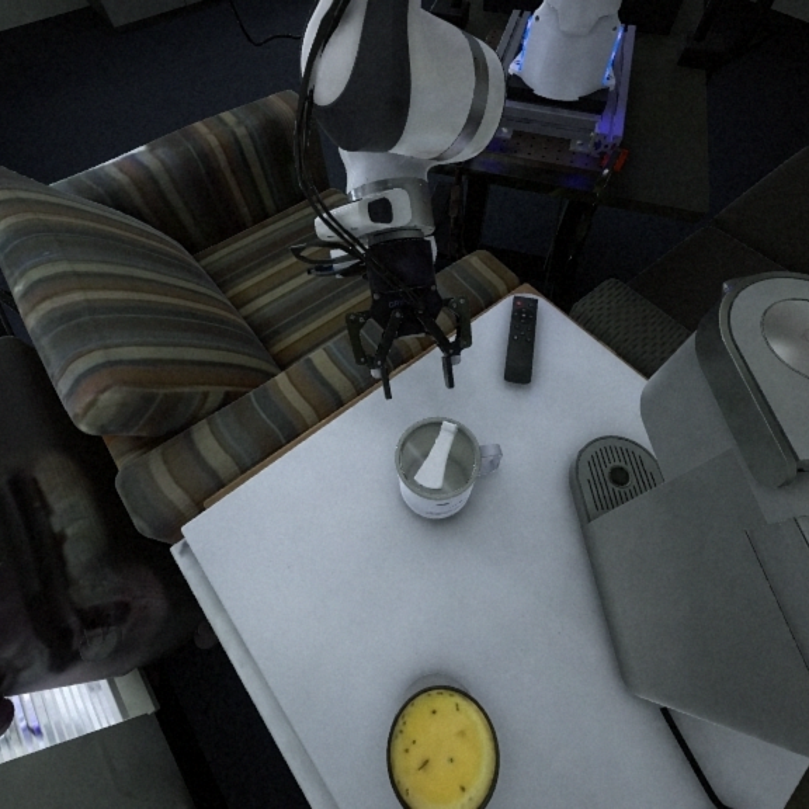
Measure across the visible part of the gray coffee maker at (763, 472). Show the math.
True size ≈ 29.2 cm
Edge pixels: (763, 272), (763, 741)
Size in pixels = 741 − 272 = 469 px
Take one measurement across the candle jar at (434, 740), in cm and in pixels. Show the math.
True size ≈ 8.6 cm
Edge pixels: (387, 740), (496, 740)
Size in pixels = 496 − 387 = 109 px
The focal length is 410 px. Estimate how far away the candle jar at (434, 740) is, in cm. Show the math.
Distance from the camera = focal length × true size ÷ size in pixels = 410 × 8.6 ÷ 109 = 32.3 cm
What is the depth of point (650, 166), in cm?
73.8
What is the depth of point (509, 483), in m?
0.523
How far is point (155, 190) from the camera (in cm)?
91.6
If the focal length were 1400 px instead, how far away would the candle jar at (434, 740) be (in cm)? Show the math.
Distance from the camera = focal length × true size ÷ size in pixels = 1400 × 8.6 ÷ 109 = 110.5 cm
